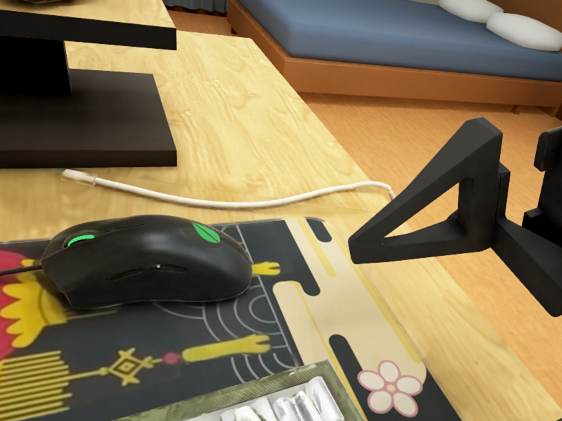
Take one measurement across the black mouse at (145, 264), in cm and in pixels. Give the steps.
True size ≈ 5.6 cm
Edge pixels: (143, 214), (148, 300)
Size in pixels = √((148 − 143)² + (300 − 214)²) = 86 px
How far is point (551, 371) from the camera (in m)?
1.45
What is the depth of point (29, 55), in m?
0.42
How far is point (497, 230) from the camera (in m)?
0.22
